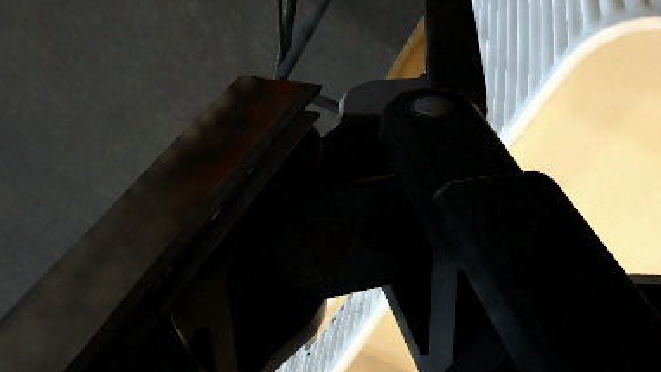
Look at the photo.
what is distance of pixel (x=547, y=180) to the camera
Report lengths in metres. 0.102
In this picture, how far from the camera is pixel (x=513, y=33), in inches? 12.9
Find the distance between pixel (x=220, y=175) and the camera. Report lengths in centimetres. 10.6
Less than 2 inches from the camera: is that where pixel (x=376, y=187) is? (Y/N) N
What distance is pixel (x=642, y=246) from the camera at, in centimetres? 48.5
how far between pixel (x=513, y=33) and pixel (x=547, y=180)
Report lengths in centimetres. 23.4
